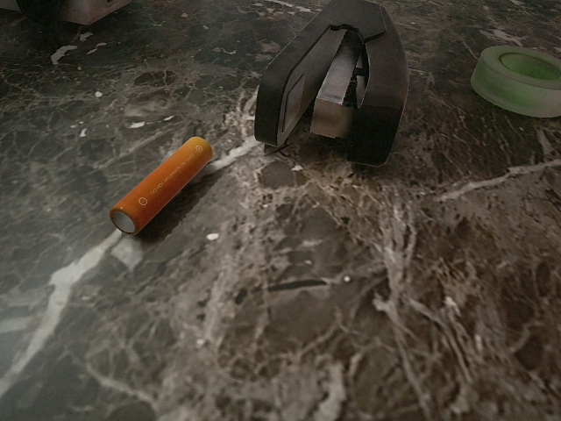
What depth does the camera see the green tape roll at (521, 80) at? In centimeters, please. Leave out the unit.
20.8
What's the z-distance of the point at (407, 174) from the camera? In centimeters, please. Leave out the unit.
17.1
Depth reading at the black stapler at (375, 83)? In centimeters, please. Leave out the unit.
15.6
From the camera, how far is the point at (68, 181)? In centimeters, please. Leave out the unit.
14.8
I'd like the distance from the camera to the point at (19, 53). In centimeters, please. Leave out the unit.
20.9
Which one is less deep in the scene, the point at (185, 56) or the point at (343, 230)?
point at (343, 230)
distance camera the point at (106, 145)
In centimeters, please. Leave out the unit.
16.5
